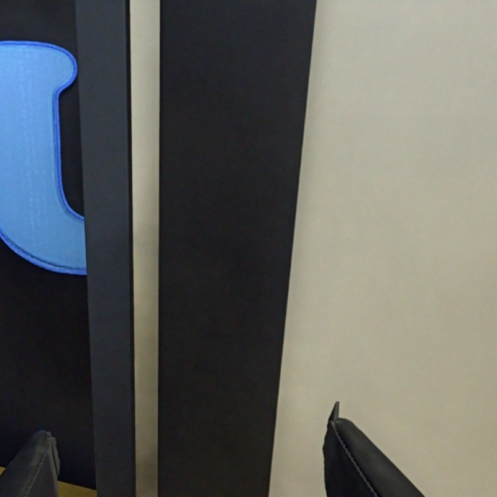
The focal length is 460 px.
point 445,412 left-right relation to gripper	Right.
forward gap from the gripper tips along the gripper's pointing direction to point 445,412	2.9 centimeters.
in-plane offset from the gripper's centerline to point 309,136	Right by 3.3 centimeters, then up by 4.8 centimeters.
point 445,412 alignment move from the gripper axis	Right by 7.6 centimeters, then down by 2.5 centimeters.
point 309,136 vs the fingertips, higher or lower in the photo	Higher.
